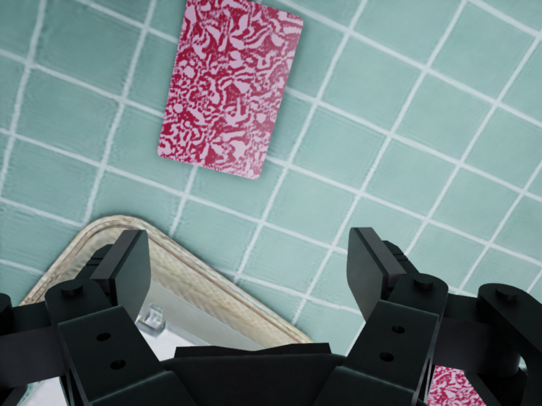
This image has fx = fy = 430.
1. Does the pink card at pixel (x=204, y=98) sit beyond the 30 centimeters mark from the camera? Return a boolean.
False
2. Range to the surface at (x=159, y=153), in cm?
23.3 centimeters.
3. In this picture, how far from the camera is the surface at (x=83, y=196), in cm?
24.2 centimeters.
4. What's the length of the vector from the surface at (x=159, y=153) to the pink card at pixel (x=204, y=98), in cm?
3.9 centimeters.
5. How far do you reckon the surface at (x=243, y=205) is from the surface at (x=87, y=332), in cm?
17.5 centimeters.
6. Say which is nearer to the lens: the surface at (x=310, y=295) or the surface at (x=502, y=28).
The surface at (x=502, y=28).
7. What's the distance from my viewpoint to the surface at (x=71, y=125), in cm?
22.7 centimeters.
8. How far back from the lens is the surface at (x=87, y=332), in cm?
8.0 centimeters.
